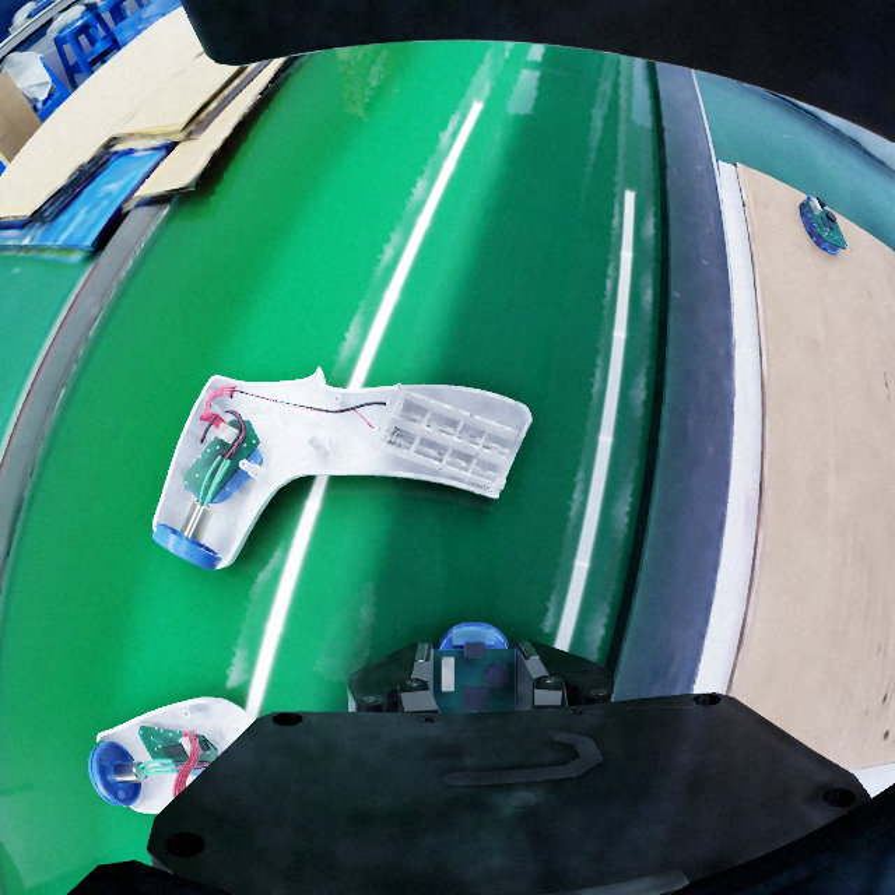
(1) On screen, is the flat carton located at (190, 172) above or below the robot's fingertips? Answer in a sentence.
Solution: In the shot, the flat carton located at (190, 172) is above the robot's fingertips.
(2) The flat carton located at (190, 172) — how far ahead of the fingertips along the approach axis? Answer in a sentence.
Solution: The forward offset of the flat carton located at (190, 172) from the gripper's fingertips along the gripper's axis is 5.0 cm.
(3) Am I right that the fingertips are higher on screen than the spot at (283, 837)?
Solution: Yes.
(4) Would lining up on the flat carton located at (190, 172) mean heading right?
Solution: No
